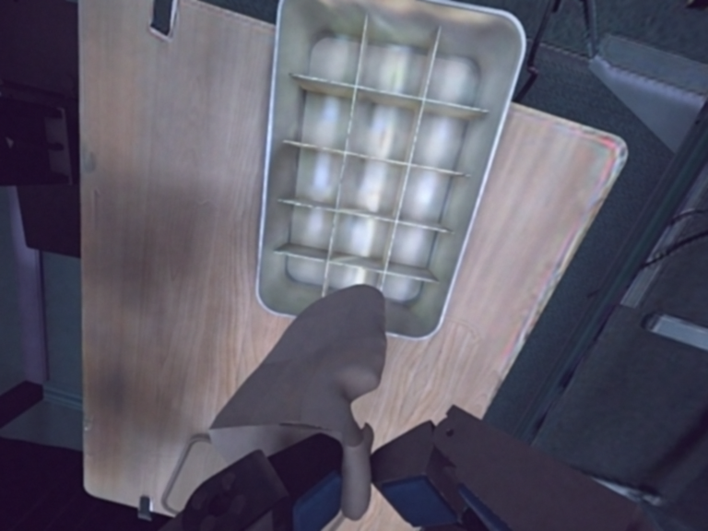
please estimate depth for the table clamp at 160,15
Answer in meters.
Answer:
0.30m
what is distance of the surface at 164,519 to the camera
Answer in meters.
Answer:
1.25m
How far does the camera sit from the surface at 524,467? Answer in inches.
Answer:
3in
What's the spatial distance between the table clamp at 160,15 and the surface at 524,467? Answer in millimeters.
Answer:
453mm
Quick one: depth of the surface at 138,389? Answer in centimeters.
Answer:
45cm
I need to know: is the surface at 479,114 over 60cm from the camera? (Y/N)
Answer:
N
